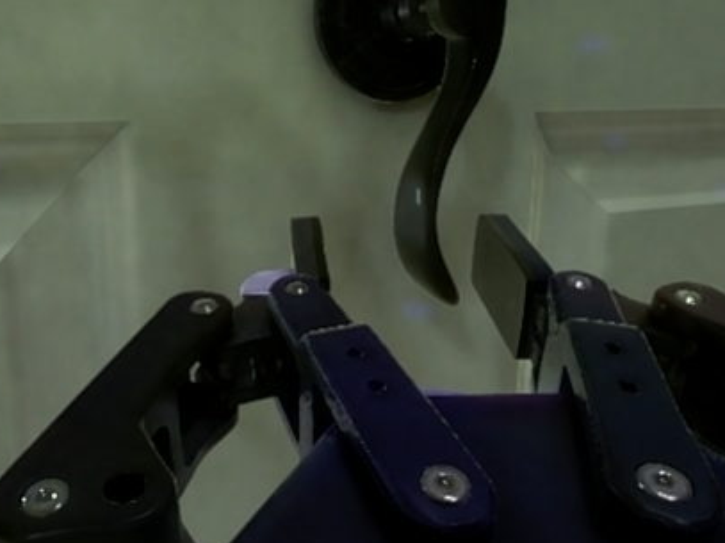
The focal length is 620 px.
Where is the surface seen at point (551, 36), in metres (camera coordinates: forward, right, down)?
(0.272, 0.080, -0.102)

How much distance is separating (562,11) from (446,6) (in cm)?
10.6

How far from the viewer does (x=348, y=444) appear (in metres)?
0.090

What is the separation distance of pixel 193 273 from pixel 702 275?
269 mm

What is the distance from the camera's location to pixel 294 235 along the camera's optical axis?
15.3 centimetres

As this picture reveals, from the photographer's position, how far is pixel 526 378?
1.067 feet

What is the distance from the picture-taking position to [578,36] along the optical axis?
0.278 meters

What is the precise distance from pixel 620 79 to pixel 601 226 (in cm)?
6.9

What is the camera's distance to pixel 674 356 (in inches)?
5.02

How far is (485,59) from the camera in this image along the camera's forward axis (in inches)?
7.73

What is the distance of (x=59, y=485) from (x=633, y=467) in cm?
7.0

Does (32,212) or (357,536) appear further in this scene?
(32,212)

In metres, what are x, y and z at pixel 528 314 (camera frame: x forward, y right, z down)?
(0.142, 0.035, 0.009)

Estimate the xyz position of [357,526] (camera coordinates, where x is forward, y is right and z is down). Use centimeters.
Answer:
(7.8, -0.1, 3.0)

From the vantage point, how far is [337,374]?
0.305 ft

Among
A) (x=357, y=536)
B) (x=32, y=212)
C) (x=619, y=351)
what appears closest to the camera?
(x=357, y=536)

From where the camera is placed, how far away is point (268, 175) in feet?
0.759

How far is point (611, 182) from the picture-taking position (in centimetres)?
31.6

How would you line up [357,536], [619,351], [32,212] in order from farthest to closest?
[32,212], [619,351], [357,536]

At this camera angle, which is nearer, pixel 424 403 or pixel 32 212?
pixel 424 403

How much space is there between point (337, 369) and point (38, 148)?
6.28 inches

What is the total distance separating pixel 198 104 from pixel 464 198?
4.77 inches
